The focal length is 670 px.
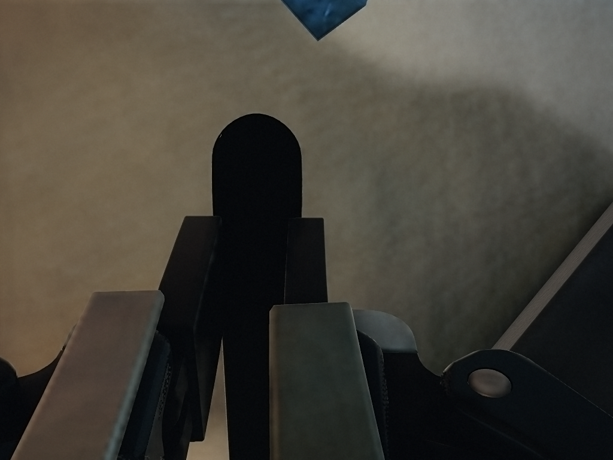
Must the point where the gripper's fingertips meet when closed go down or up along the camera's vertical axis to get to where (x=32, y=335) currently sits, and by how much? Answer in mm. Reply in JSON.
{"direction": "down", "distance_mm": 24}

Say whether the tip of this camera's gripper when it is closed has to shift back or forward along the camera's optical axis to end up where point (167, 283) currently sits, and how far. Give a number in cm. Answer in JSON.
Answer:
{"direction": "back", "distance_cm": 2.8}

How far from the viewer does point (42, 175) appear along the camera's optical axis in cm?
20.9

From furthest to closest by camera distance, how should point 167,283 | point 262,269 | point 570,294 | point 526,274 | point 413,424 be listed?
1. point 526,274
2. point 570,294
3. point 262,269
4. point 167,283
5. point 413,424

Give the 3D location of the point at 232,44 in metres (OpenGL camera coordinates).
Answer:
(-0.025, 0.062, -0.223)

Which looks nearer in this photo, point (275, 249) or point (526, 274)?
point (275, 249)

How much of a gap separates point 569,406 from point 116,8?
201 millimetres

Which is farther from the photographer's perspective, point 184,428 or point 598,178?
point 598,178

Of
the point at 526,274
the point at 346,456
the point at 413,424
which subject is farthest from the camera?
the point at 526,274

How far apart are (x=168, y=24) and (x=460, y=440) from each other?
0.606ft

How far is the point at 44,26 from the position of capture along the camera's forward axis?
0.224 meters

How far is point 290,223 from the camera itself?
123mm

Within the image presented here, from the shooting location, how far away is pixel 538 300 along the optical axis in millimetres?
184

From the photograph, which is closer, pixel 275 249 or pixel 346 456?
pixel 346 456

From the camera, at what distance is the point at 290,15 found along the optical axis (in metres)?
0.226

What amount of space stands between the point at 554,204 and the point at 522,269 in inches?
0.94

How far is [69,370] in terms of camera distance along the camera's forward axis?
0.071 meters

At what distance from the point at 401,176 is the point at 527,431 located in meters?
0.141

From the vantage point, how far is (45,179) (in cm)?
20.8

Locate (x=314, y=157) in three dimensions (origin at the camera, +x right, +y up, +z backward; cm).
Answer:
(0.3, 2.3, -21.1)

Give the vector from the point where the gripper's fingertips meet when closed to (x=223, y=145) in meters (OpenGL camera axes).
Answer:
(-0.007, 0.023, -0.001)

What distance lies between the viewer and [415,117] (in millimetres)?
215

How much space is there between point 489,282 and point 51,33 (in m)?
0.164

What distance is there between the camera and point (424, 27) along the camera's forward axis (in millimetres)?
225

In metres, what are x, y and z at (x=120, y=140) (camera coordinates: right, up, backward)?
(-0.059, 0.029, -0.212)

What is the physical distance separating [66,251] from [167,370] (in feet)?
0.426

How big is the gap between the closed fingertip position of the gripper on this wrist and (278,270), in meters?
0.005
